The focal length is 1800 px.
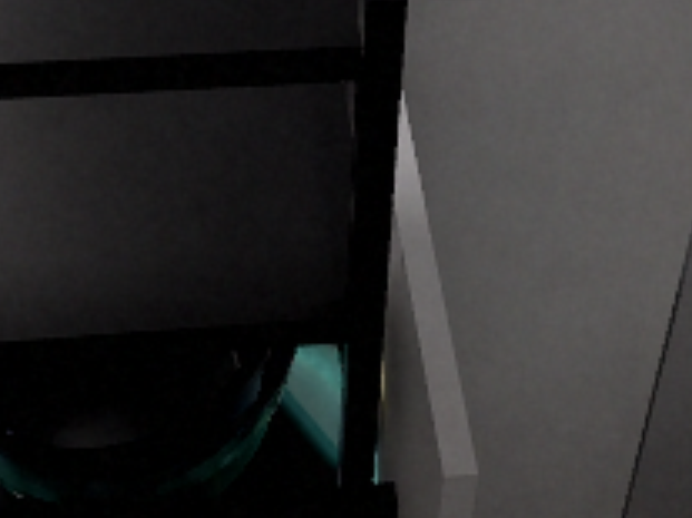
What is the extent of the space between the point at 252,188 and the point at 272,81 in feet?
1.191

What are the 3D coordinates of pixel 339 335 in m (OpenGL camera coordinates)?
(-0.006, -0.075, -1.773)

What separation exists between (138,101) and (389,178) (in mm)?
438

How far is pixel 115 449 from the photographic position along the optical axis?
1.905 m

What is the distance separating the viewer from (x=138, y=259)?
1.796m

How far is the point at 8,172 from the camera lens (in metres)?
1.872

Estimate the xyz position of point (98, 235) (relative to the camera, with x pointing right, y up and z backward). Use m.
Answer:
(-0.248, 0.024, -1.816)

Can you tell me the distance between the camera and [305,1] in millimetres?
1529

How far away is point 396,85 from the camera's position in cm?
152.7

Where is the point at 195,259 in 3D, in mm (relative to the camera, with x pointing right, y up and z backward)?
(-149, 0, -1798)

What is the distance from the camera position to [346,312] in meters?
1.757

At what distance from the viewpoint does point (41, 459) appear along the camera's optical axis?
6.224 feet

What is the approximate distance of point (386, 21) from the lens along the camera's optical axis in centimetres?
147.3

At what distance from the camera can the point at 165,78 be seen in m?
1.497
